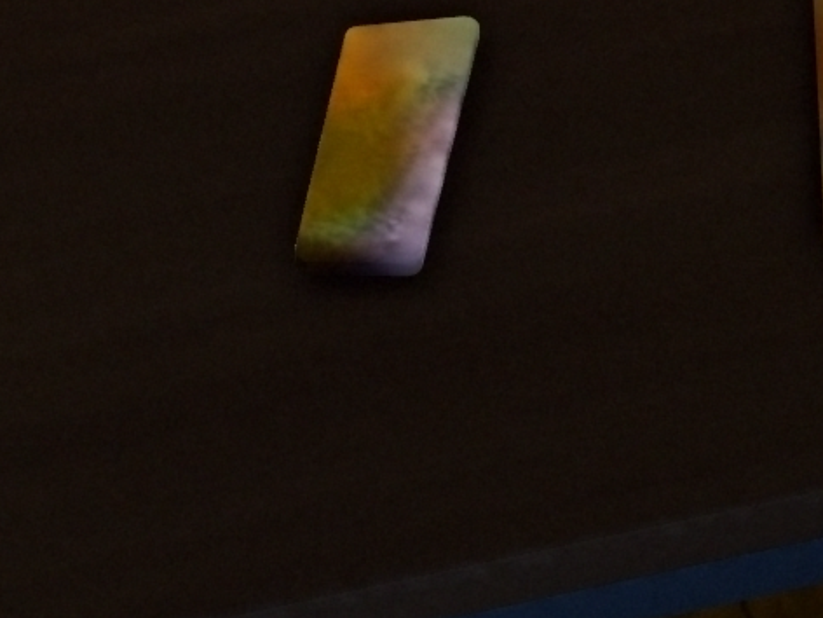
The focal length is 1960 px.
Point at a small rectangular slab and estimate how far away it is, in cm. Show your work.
Pixel: (358, 208)
Endpoints: (322, 129), (447, 160)
Apparent span = sqrt((447 - 322)**2 + (160 - 129)**2) = 129 px
Actual span ~ 3.4 cm
Distance from the camera = focal length * actual span / apparent span = 1960 * 3.4 / 129 = 51.7 cm
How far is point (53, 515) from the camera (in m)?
0.448
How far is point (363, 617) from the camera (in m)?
0.443
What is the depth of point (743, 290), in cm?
48.3
